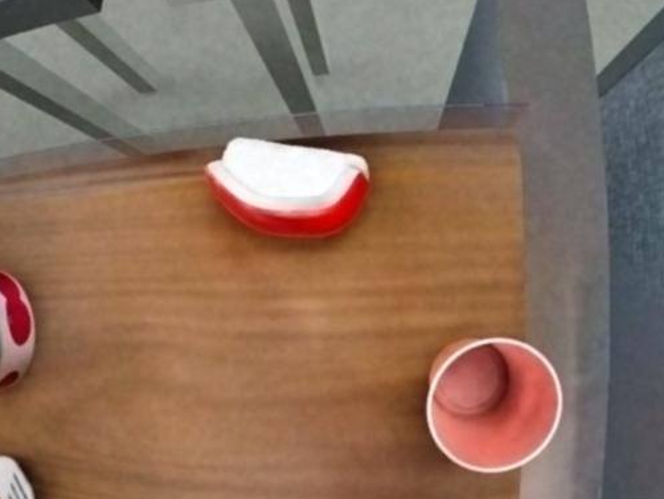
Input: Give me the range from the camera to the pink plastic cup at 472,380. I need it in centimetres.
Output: around 20.0cm
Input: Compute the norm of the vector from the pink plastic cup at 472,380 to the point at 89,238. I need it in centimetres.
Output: around 17.8cm
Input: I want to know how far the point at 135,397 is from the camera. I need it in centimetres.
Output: around 21.6cm
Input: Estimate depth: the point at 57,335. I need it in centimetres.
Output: around 22.2cm
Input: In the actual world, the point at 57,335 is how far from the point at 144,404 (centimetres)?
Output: around 5.4cm
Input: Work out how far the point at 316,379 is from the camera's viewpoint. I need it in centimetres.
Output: around 20.8cm
